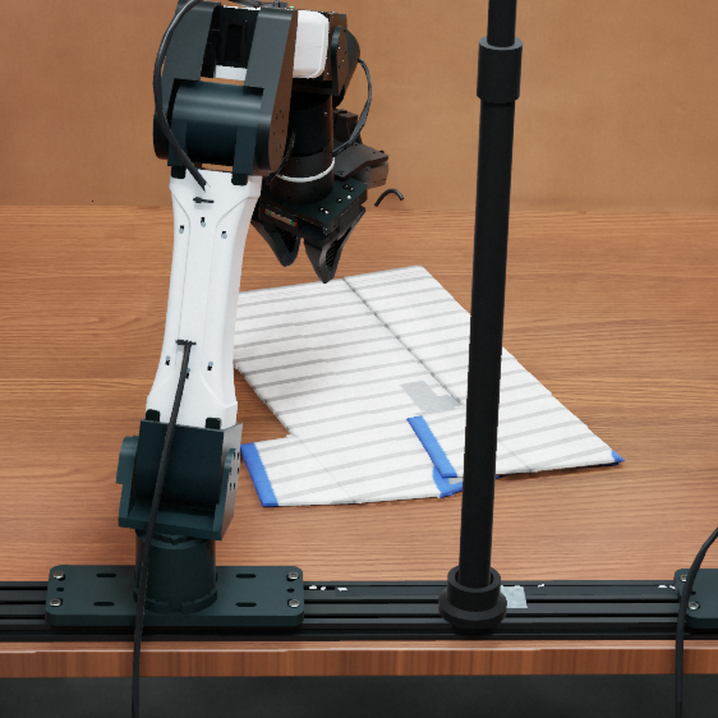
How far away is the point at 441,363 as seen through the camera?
243.7cm

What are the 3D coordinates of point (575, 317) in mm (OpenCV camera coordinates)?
(209, -40, 2546)

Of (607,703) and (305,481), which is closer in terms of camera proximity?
(305,481)

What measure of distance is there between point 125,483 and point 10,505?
23.2cm

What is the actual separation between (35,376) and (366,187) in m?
0.356

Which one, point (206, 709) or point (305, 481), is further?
point (206, 709)

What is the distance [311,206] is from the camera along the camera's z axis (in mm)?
2313

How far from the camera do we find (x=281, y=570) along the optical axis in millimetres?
2086

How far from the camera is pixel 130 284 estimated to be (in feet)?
8.466

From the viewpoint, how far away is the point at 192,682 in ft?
10.692

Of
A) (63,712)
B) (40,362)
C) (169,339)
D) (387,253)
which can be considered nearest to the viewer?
(169,339)

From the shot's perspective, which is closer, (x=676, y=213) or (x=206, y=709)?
(x=676, y=213)

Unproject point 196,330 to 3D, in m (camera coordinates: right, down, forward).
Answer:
(-0.123, -0.022, 1.990)

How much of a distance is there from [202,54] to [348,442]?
0.457 m

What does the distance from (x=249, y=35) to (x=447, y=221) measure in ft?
2.410

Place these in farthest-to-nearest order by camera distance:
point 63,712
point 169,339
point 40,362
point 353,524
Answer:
point 63,712
point 40,362
point 353,524
point 169,339

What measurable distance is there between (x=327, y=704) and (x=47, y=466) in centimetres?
103.8

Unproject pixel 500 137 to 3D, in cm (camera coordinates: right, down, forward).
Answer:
(10.0, -15.7, 186.6)

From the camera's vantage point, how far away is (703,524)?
222.1 cm

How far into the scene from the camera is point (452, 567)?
2.063 meters

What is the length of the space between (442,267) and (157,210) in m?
0.315

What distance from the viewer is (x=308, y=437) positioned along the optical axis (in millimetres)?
2319

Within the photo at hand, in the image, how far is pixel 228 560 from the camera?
2.150 m
